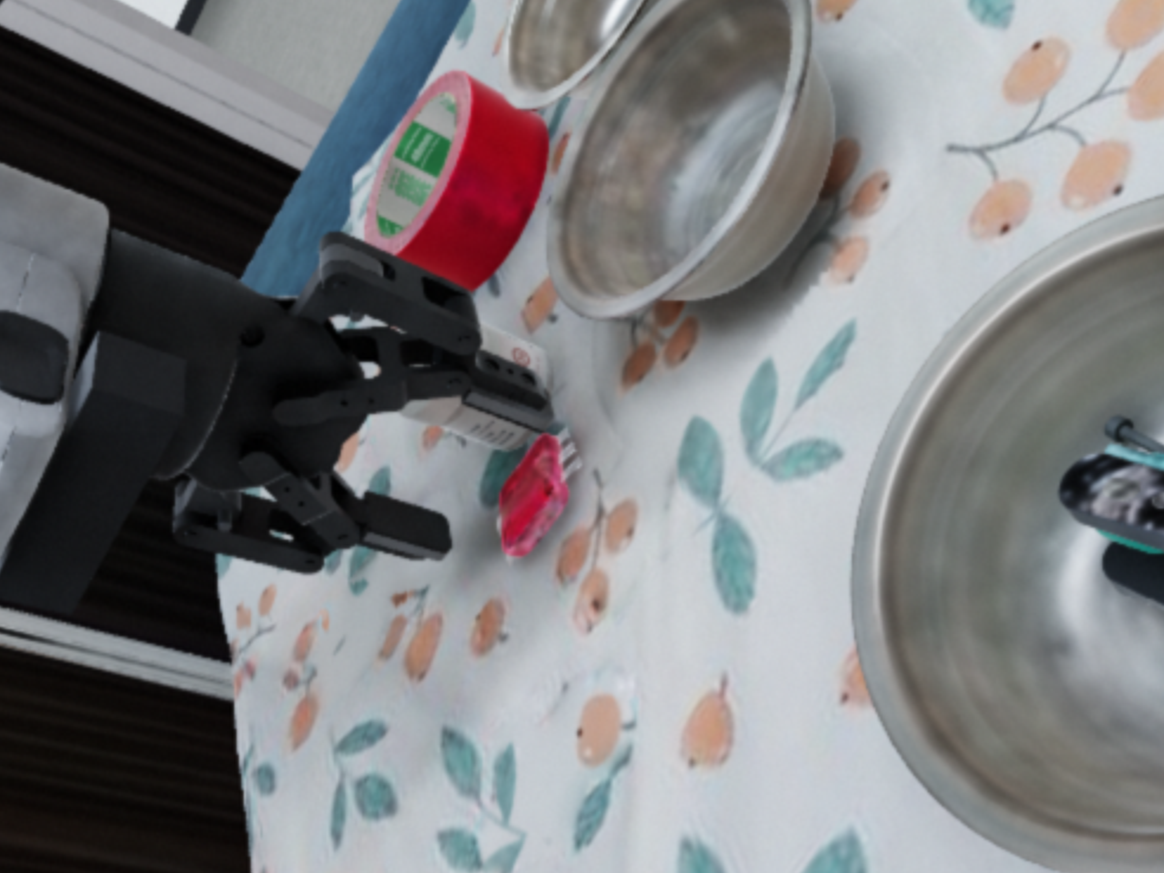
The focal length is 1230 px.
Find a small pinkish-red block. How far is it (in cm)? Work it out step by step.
Pixel: (526, 521)
Opposite edges: (501, 544), (571, 440)
Size in pixels = sqrt((571 - 501)**2 + (544 - 440)**2) = 125 px
Physical size ~ 5.0 cm
Distance from the camera = focal length * physical size / size in pixels = 1230 * 5.0 / 125 = 49.2 cm
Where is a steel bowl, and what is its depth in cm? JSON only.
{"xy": [642, 223], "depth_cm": 47.5}
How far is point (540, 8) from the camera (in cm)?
57.1
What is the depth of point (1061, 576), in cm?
28.8
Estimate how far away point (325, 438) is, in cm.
44.2
